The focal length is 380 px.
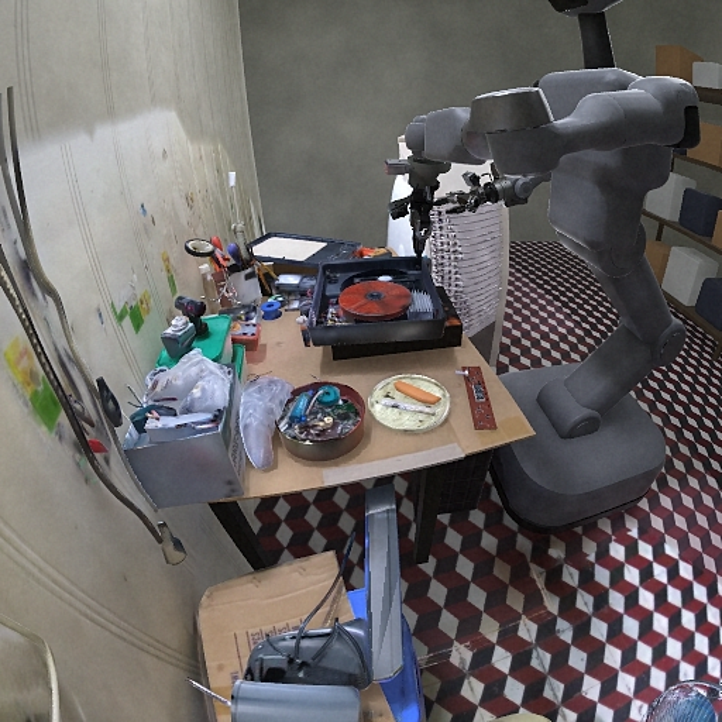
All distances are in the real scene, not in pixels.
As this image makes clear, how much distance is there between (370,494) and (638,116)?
2.364 ft

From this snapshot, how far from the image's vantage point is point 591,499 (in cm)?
86.5

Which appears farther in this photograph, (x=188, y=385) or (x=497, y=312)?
(x=497, y=312)

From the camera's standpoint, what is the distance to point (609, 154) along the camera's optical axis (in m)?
0.496

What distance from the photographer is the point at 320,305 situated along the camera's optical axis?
2.858 ft

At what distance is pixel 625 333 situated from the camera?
0.936 metres

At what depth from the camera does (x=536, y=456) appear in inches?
37.73

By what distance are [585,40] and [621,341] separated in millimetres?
827

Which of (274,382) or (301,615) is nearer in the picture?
(301,615)

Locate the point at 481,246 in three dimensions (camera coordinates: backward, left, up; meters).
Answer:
(-1.321, -0.455, 0.433)

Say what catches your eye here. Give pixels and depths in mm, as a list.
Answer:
- translucent plastic bag (271, 398): 612 mm

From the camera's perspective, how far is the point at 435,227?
1201 mm

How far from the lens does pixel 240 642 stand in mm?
452

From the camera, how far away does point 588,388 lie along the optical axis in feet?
3.192

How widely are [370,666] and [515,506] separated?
763 mm

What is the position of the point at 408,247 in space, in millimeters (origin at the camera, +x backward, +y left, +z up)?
(-1395, -182, 438)

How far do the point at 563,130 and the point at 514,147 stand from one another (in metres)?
0.073
